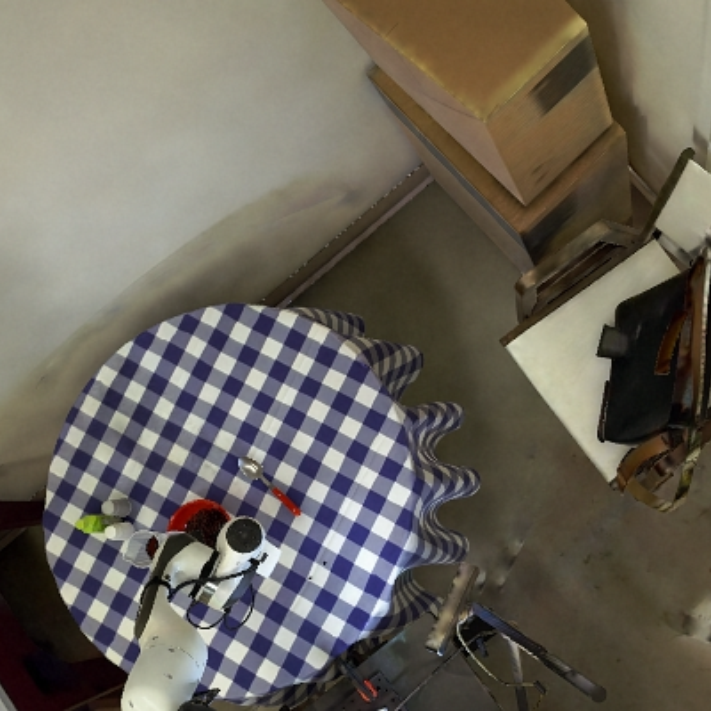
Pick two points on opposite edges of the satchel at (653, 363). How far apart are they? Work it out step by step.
Actual span ≈ 52.6 cm
Edge pixels: (635, 497), (666, 279)
Apparent span = √((666 - 635)² + (497 - 279)²) = 220 px
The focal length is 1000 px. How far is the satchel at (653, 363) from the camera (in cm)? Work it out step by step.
Distance from the camera = focal length × actual span / apparent span = 1000 × 52.6 / 220 = 239.1 cm
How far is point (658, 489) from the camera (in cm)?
287.7
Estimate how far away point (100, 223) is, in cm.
219.9
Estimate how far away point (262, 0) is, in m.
1.963
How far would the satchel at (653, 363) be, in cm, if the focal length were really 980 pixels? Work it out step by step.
Distance from the camera = focal length × actual span / apparent span = 980 × 52.6 / 220 = 234.3 cm
